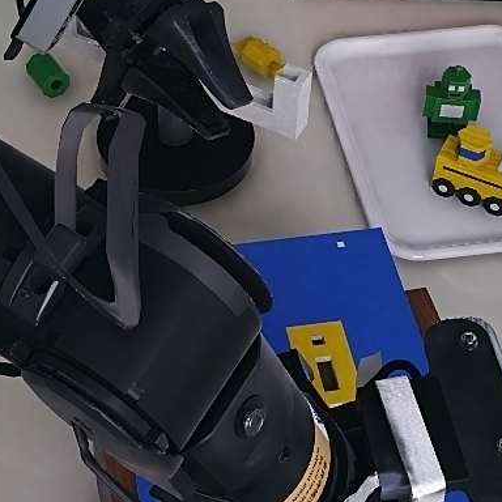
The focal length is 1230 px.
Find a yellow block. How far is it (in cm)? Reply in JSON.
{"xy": [263, 51], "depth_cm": 107.6}
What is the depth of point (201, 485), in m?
0.375
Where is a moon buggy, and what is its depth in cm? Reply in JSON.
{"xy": [466, 152], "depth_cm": 94.0}
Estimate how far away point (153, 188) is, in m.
0.966
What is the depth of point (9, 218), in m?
0.357
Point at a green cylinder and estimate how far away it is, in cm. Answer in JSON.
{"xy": [50, 73], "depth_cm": 105.7}
